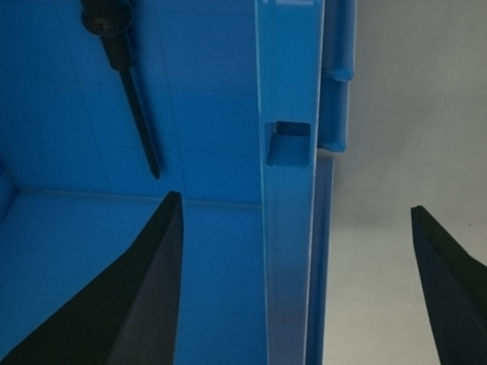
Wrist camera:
What lateral offset do the fingertips have to make up to be aligned with the screwdriver? In m, please. Round it. left by 0.06
How far do I shift left or right to line up with the spot at pixel (85, 203)? In m, please. Round it. left by 0.09
How far laterally do the gripper fingers have to travel to be aligned with the spot at pixel (397, 329)? In m, please. Round it. right by 0.06
Determine the vertical component, in the gripper camera image, of the screwdriver's offset from the gripper's pointing line. In m, please. Round it. up by 0.04
What vertical offset, in the gripper frame, lies between the spot at pixel (397, 329) and the gripper's approach axis? In m, please. Round it. down by 0.16
